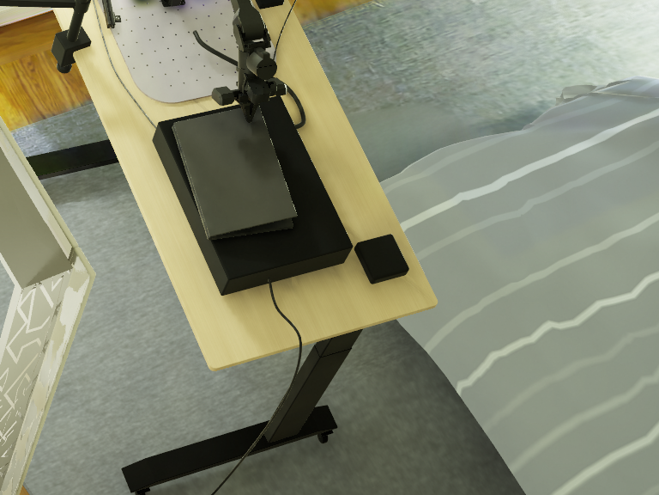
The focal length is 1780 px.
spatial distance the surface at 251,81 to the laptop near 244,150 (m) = 0.18
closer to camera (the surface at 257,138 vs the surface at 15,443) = surface at 15,443
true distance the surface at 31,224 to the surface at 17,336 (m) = 0.23
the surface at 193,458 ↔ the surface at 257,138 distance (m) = 1.11
